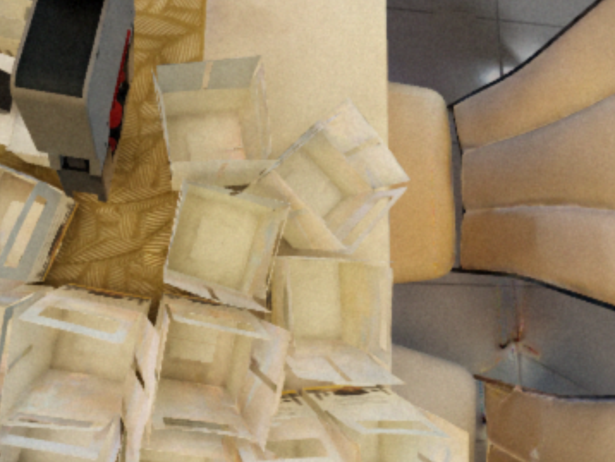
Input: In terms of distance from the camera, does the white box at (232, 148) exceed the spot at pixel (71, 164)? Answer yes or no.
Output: yes
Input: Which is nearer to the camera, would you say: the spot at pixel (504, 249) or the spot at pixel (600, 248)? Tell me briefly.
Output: The spot at pixel (600, 248) is closer to the camera.
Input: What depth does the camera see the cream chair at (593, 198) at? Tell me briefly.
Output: The depth is 30.5 in.
